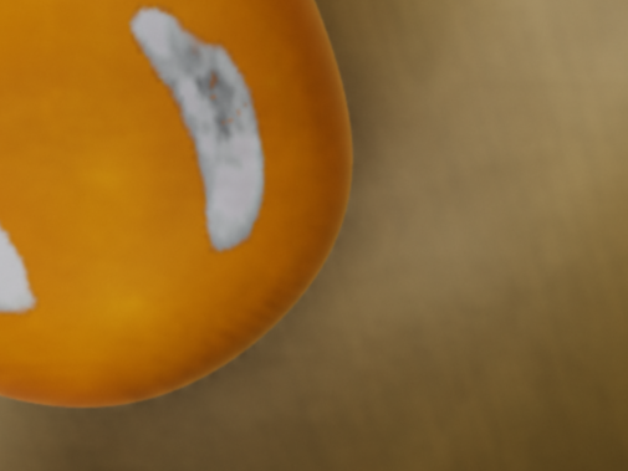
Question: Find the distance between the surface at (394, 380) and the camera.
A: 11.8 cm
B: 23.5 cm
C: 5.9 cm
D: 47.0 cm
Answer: B

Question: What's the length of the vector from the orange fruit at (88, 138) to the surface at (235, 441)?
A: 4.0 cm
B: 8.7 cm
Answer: B

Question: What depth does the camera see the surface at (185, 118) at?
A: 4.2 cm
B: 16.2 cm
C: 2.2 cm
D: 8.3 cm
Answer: B

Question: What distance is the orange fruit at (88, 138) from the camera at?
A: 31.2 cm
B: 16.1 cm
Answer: B

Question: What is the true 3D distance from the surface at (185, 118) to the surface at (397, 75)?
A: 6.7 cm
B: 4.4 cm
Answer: A

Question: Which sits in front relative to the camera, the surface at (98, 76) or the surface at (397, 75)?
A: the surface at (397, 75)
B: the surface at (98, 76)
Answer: B

